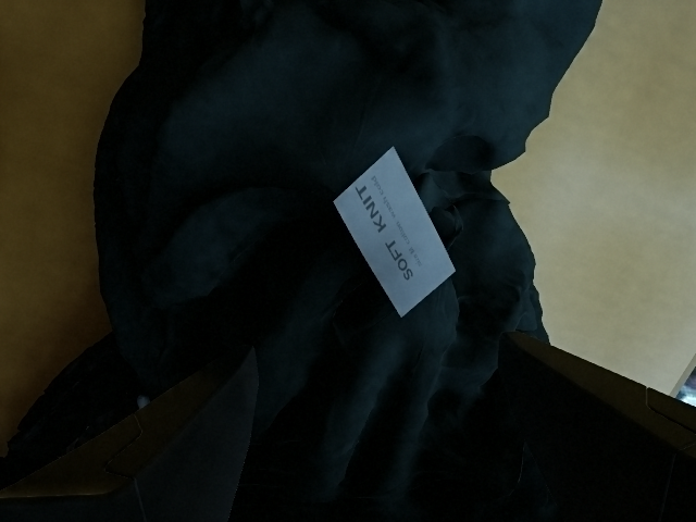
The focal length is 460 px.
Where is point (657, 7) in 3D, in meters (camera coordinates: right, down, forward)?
(0.160, -0.131, 0.238)

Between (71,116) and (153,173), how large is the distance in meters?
0.106

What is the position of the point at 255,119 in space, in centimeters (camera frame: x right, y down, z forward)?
(-2.3, -3.5, 11.3)

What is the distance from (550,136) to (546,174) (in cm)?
2.0

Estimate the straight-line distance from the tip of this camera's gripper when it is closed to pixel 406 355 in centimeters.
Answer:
2.9

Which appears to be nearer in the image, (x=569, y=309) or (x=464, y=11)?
(x=464, y=11)

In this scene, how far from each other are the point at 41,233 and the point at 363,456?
0.173 metres

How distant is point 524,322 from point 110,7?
0.203 m

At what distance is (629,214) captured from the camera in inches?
10.90

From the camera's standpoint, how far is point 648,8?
237 millimetres

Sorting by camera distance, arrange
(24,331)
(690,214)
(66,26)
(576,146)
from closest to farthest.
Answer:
(66,26) < (24,331) < (576,146) < (690,214)

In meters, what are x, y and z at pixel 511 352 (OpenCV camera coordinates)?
(0.035, 0.020, 0.100)

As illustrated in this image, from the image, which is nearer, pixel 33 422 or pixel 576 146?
pixel 33 422

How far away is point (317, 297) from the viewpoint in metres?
0.134

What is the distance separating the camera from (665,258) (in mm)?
294

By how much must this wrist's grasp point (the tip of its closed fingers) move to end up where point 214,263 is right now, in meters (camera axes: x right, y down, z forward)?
(-0.045, -0.023, 0.023)

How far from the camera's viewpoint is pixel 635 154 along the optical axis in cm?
26.4

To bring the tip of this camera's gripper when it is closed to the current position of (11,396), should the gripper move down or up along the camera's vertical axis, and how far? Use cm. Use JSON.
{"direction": "down", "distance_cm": 4.4}

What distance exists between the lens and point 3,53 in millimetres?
184

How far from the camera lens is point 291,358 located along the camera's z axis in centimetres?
13.6

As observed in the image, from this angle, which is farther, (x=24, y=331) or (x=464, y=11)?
(x=24, y=331)

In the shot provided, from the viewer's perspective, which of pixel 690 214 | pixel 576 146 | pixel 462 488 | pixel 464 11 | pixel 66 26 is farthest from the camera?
pixel 690 214

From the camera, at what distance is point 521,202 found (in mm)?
258

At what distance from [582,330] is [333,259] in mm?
232

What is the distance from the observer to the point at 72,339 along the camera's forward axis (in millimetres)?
228

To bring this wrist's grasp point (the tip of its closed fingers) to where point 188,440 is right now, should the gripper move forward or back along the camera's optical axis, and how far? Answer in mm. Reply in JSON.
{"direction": "back", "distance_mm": 38}

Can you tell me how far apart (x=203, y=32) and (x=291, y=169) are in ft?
0.182
